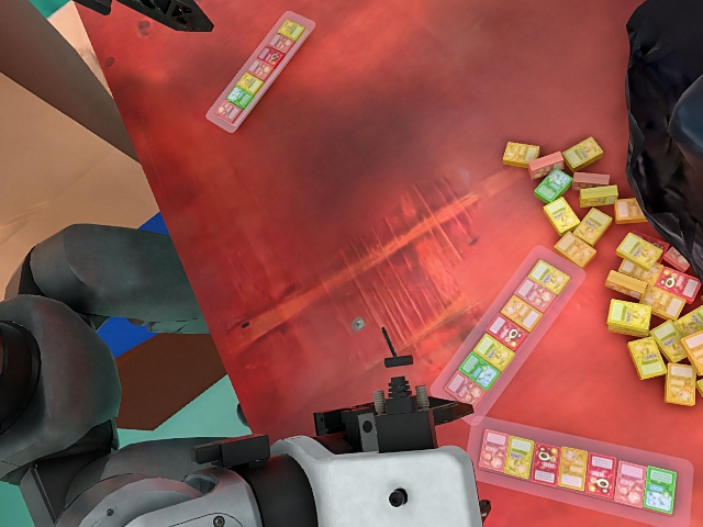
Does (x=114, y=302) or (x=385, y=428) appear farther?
(x=114, y=302)

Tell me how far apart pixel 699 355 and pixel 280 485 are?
0.939ft

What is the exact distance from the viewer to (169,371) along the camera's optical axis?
1.087m

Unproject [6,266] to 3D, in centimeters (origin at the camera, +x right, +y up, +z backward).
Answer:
(-40.3, -0.3, -69.4)

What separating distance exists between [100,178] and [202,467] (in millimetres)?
360

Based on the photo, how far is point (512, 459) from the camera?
15.77 inches

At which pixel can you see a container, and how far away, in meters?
(627, 491), 0.374 meters

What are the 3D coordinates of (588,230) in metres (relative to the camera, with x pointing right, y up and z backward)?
(0.173, 0.024, -0.434)

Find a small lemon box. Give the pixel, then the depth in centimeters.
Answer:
(562,210), 44.5 centimeters

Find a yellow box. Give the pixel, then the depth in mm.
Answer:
(657, 296), 405 mm

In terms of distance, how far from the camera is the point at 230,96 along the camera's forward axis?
0.582 m

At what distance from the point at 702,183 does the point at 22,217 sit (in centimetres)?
65.1

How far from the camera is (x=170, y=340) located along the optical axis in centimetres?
100.3

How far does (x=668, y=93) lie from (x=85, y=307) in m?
0.523

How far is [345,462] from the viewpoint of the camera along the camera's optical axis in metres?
0.225

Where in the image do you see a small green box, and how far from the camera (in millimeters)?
(559,182), 452 millimeters

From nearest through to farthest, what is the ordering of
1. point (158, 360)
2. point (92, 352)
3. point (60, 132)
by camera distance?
point (92, 352), point (60, 132), point (158, 360)

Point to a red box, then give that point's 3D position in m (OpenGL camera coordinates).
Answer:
[682,286], at (0.224, -0.015, -0.403)

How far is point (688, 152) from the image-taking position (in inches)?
14.85

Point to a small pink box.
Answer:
(543,165)

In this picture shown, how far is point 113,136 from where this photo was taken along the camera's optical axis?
672mm

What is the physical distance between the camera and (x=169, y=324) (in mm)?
655

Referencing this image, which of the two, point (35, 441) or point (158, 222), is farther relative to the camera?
point (158, 222)
